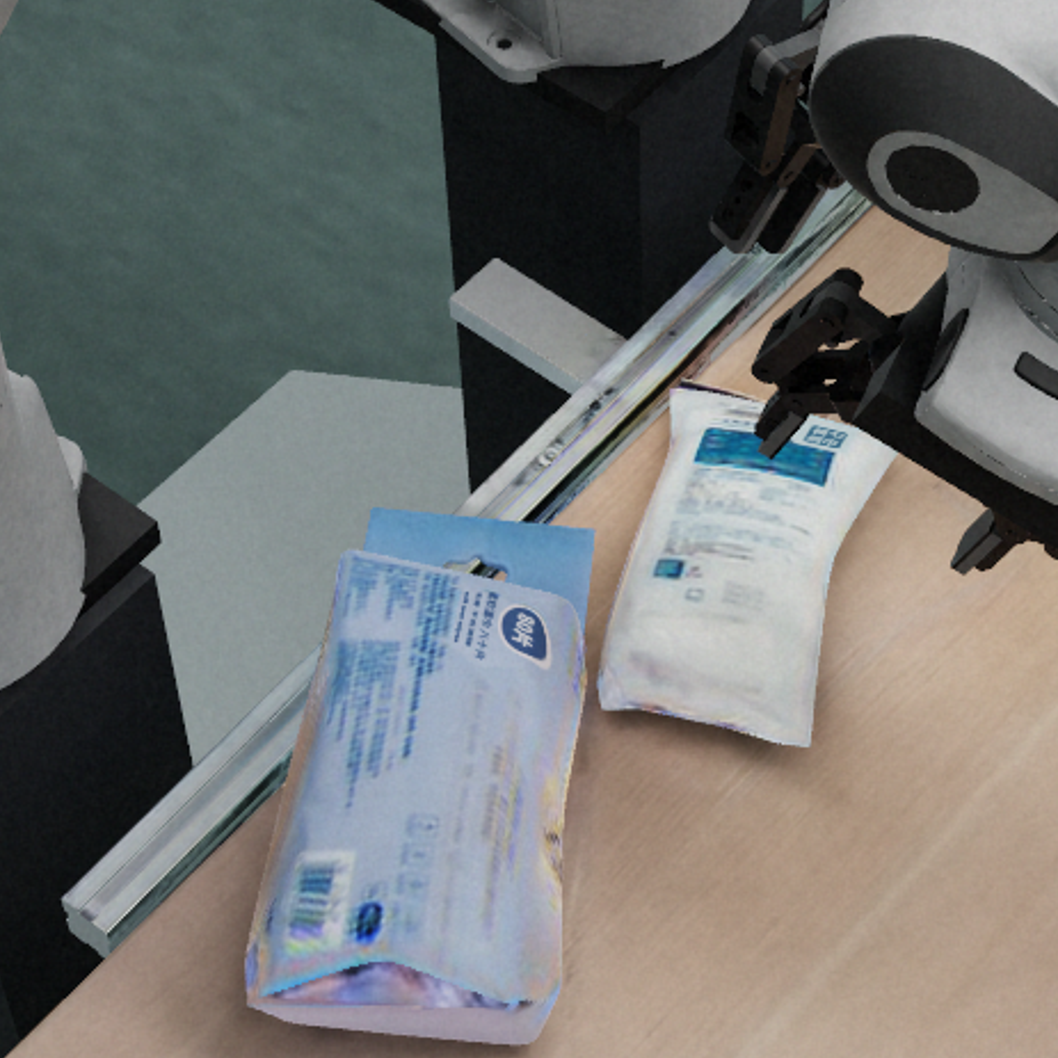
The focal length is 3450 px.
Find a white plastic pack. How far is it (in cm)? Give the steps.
Location: (730, 547)
Opposite edges: (633, 540), (827, 592)
Span in pixels = √((827 − 633)² + (592 − 540)²) = 201 px
True span ≈ 9.3 cm
Depth = focal length × true span ÷ span in pixels = 3450 × 9.3 ÷ 201 = 159.6 cm
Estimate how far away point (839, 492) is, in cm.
157.4
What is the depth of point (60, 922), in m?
1.693
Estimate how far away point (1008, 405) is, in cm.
121.0
